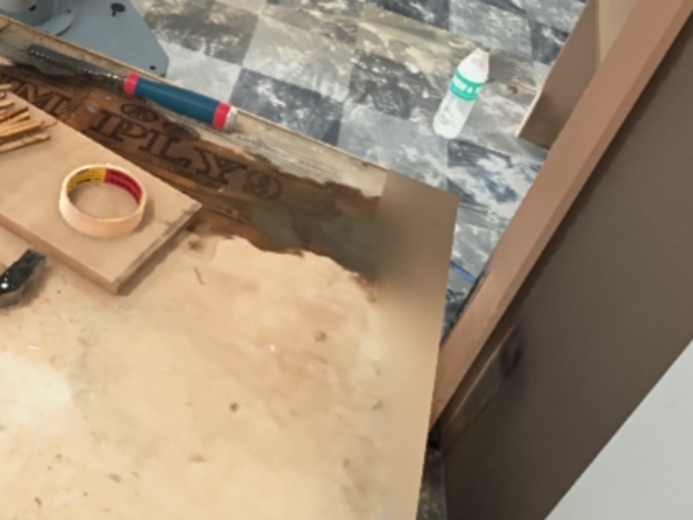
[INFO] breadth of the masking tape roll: 0.09 m
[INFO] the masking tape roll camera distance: 0.94 m
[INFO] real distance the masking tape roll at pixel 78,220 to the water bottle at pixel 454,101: 1.53 m
